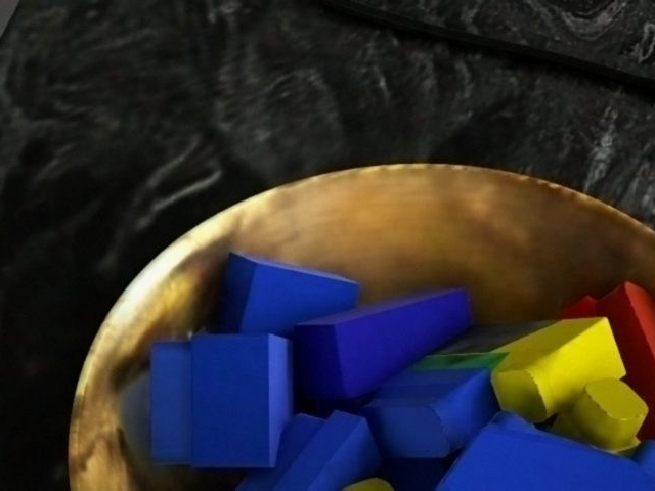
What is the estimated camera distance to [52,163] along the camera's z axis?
1.25 meters

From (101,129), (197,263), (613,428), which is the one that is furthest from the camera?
(101,129)

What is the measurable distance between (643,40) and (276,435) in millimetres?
440

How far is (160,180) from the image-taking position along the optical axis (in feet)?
4.07

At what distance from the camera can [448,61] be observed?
1.32 metres

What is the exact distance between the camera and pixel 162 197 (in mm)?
1231

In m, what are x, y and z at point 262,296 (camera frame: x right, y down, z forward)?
(-0.033, 0.026, 1.079)

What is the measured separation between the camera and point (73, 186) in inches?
48.61

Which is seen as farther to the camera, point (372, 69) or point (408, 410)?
point (372, 69)

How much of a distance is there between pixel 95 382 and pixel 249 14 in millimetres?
382

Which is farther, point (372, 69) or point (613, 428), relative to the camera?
point (372, 69)

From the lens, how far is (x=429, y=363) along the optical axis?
3.537 ft

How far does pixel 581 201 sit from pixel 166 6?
1.151 ft

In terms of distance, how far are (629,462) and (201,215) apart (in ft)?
1.09

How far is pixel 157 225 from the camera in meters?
1.22

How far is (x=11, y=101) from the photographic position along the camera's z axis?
1.28 metres

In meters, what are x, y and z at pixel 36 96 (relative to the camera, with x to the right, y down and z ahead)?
(-0.176, -0.090, 1.284)
